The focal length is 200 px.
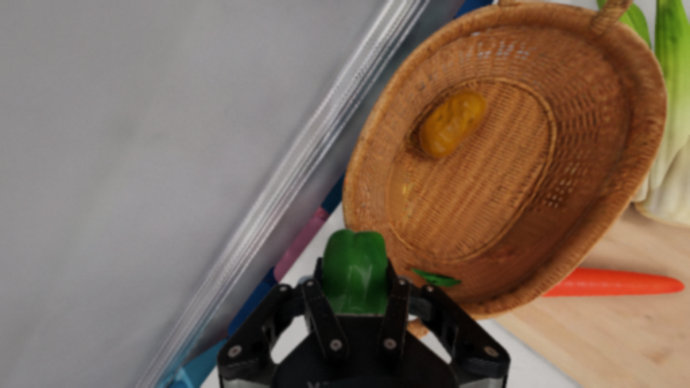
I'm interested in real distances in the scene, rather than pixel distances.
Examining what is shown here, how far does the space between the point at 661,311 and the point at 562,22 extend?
0.335 metres

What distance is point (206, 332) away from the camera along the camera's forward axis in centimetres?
77.7

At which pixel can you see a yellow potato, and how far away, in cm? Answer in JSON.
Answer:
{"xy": [452, 116], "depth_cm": 25.4}

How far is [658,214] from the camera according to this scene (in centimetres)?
21.0

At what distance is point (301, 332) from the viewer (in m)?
0.399

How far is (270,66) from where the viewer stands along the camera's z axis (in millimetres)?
343

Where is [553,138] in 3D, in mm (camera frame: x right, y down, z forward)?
(264, -71, 258)

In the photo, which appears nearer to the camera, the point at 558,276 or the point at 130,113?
the point at 558,276

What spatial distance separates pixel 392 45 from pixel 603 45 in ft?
1.144

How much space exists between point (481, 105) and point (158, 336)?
901 mm

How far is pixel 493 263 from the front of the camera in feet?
0.842

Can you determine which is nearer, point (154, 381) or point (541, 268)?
point (541, 268)

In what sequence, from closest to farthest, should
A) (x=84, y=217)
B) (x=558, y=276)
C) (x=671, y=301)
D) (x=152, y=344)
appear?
(x=558, y=276)
(x=671, y=301)
(x=84, y=217)
(x=152, y=344)

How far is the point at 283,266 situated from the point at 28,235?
19.72 inches

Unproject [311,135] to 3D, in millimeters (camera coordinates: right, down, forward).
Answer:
(-77, -136, 472)

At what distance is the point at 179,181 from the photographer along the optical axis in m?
0.344

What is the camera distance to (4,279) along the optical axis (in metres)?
0.251

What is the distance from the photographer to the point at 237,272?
1.795ft

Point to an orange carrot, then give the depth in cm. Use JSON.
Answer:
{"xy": [608, 283], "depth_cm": 22.2}
